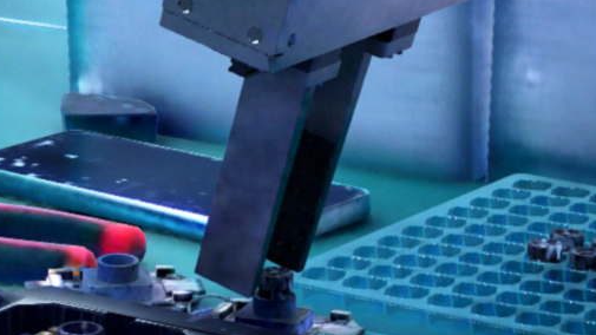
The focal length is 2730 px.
depth of the black phone at pixel [115, 169]
[inches]
47.0 inches
distance camera pixel [15, 20]
[inches]
61.2 inches
Which one is more distant from the lens: pixel [10, 329] or pixel [345, 236]?
Pixel [345, 236]
